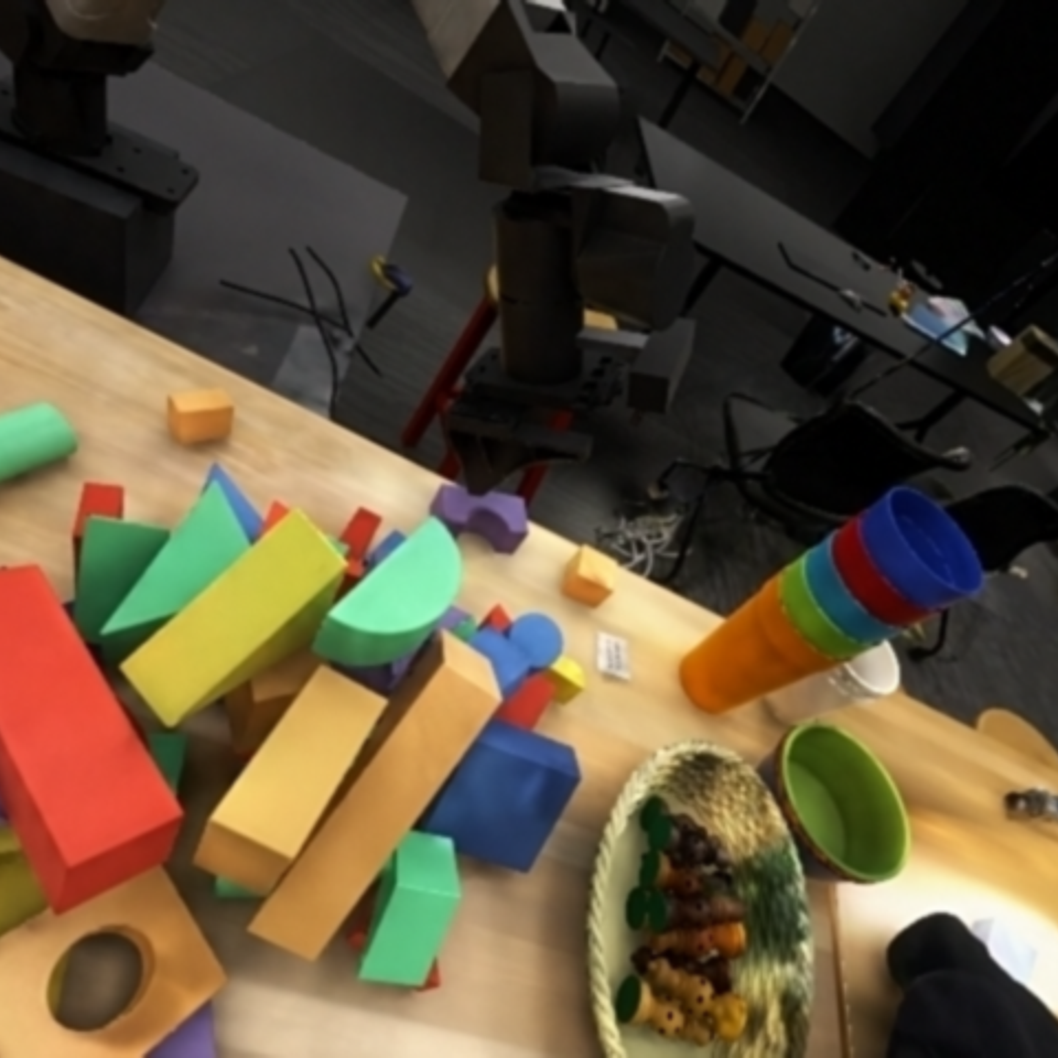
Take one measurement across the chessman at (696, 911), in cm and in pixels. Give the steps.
Real size ≈ 7.0 cm
Endpoints: (648, 911), (747, 911)
Size in pixels = 747 - 648 = 99 px
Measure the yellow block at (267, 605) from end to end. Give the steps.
Real size ≈ 10.5 cm
Endpoints: (153, 709), (332, 547)
Size in pixels = √((332 - 153)² + (709 - 547)²) = 241 px
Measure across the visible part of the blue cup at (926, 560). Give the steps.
Real size ≈ 8.5 cm
Endpoints: (879, 500), (959, 601)
Size in pixels = √((959 - 879)² + (601 - 500)²) = 129 px
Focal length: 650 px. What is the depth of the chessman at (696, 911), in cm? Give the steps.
Depth = focal length · real size / size in pixels = 650 · 7.0 / 99 = 46.0 cm
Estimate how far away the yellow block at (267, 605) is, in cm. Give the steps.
Depth = focal length · real size / size in pixels = 650 · 10.5 / 241 = 28.3 cm
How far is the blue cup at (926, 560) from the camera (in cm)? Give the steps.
Depth = focal length · real size / size in pixels = 650 · 8.5 / 129 = 42.8 cm
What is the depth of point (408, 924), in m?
0.337
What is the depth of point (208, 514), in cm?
35.5
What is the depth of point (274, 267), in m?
0.841
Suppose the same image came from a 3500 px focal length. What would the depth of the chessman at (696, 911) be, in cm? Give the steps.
Depth = focal length · real size / size in pixels = 3500 · 7.0 / 99 = 247.5 cm
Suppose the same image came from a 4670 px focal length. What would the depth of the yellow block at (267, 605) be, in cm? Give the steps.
Depth = focal length · real size / size in pixels = 4670 · 10.5 / 241 = 203.5 cm
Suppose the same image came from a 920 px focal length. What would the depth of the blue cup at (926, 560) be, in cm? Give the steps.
Depth = focal length · real size / size in pixels = 920 · 8.5 / 129 = 60.6 cm
